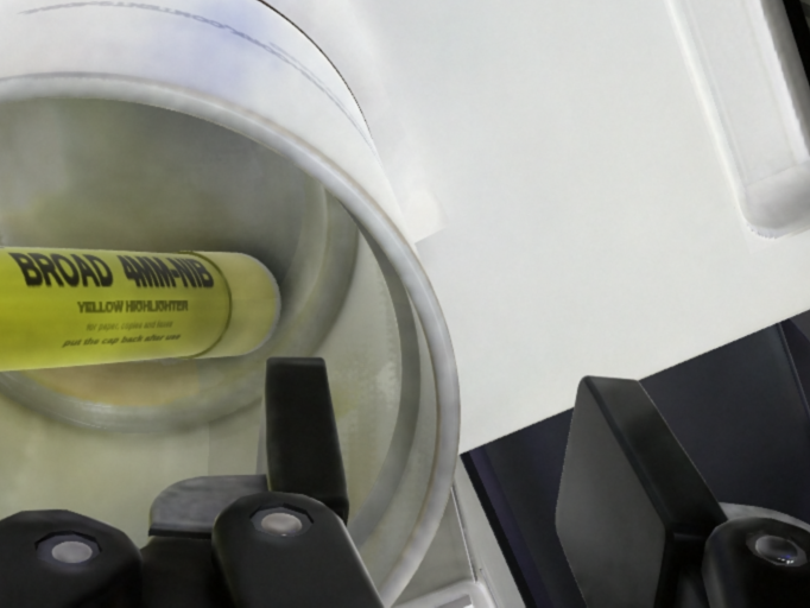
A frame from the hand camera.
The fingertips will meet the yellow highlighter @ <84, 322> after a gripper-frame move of 4.5 cm to the left, 0.6 cm up and 2.3 cm forward.
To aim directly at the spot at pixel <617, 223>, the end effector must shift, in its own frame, down.
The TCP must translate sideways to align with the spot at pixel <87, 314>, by 4.5 cm to the left.
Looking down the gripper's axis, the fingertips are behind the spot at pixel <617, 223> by 11.0 cm.
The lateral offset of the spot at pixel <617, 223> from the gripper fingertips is 5.2 cm to the right.
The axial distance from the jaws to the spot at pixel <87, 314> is 2.4 cm.
